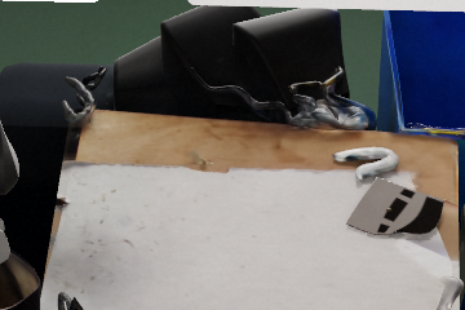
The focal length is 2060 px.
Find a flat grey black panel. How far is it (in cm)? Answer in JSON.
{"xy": [397, 208], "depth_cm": 413.9}
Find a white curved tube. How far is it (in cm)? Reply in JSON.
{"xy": [366, 153], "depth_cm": 425.8}
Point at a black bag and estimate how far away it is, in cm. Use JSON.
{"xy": [287, 71], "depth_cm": 438.8}
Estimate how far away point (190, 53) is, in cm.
441.7
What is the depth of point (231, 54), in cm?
443.8
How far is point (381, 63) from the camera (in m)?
4.77
